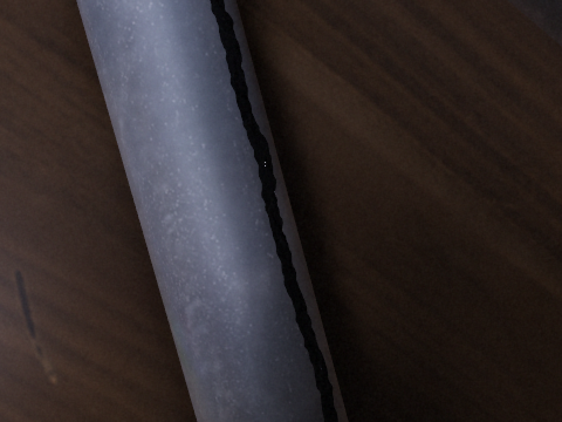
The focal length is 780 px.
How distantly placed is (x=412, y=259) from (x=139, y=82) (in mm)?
122

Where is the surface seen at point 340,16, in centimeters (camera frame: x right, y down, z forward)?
(2.0, -6.7, 27.1)

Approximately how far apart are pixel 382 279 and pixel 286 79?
78 mm

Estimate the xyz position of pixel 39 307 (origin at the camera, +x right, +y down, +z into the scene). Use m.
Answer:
(-0.077, 0.031, 0.246)

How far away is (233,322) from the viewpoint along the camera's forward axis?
219 millimetres

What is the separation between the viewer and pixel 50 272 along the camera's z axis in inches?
9.72

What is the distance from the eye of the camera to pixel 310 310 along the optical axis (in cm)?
23.2

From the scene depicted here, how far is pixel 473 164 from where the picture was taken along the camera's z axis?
28.8 centimetres

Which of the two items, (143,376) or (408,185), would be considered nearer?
(143,376)

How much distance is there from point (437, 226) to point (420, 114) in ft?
0.134

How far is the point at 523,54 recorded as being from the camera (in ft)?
0.958

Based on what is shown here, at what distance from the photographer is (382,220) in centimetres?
27.8

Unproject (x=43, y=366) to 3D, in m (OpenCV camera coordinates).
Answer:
(-0.076, 0.050, 0.247)

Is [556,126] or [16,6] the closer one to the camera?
[16,6]

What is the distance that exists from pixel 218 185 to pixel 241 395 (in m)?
0.060

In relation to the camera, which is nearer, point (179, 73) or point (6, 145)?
point (179, 73)

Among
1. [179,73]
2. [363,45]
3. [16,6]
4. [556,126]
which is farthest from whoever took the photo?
[556,126]

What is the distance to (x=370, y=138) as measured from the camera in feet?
0.905

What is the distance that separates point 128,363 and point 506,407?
0.142 meters

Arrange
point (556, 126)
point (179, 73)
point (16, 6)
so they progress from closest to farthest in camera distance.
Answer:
point (179, 73) < point (16, 6) < point (556, 126)

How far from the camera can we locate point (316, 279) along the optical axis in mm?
272

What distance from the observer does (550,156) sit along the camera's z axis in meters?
0.296

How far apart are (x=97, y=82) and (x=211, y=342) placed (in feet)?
0.303
